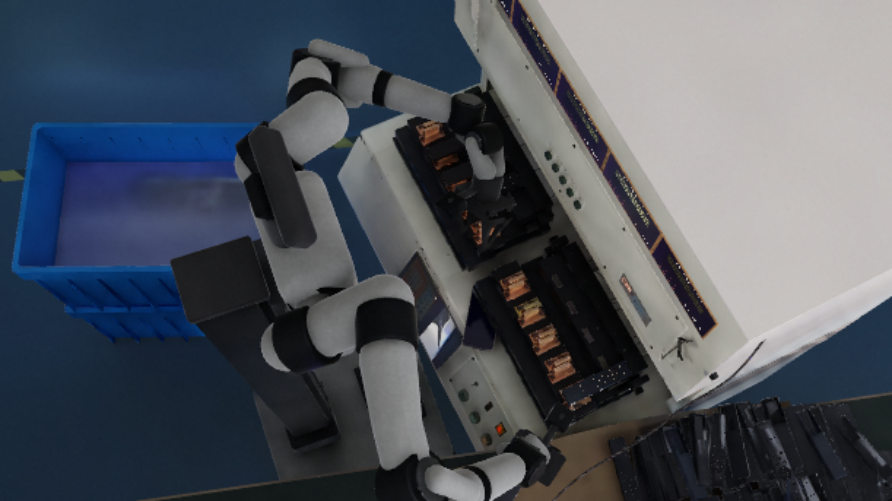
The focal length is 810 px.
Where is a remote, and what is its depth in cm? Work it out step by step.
Pixel: (673, 443)
Edges: (671, 428), (700, 499)
Apparent span = √((700 − 671)² + (499 − 428)²) = 77 px
True span ≈ 15.5 cm
Distance = focal length × true span / apparent span = 810 × 15.5 / 77 = 163.1 cm
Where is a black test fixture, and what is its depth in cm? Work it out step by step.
Pixel: (546, 338)
Edges: (527, 261), (604, 406)
Apparent span = √((604 − 527)² + (406 − 261)²) = 164 px
True span ≈ 37.2 cm
Distance = focal length × true span / apparent span = 810 × 37.2 / 164 = 183.7 cm
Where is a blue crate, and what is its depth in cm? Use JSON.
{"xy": [40, 225], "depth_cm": 202.8}
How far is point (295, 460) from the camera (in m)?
2.189
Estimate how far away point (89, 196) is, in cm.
215.1
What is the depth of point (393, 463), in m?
1.055
